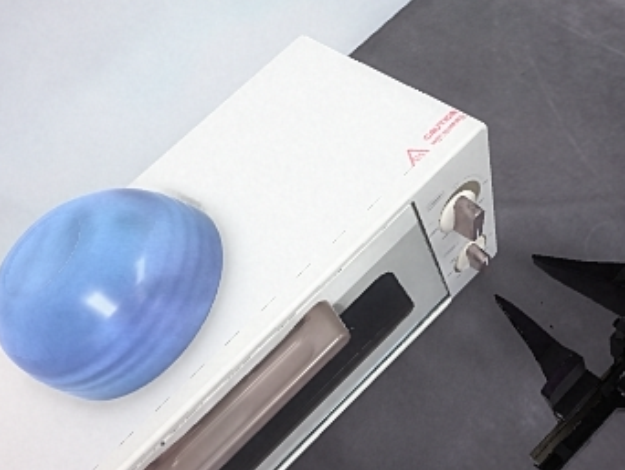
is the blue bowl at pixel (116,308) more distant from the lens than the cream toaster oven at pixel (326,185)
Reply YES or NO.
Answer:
NO.
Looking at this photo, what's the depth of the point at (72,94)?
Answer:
50.5 centimetres.
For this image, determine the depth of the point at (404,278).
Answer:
26.4 centimetres.
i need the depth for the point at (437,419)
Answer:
31.7 centimetres.
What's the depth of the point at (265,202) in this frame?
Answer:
25.4 centimetres.
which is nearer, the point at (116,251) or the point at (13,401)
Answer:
The point at (116,251).
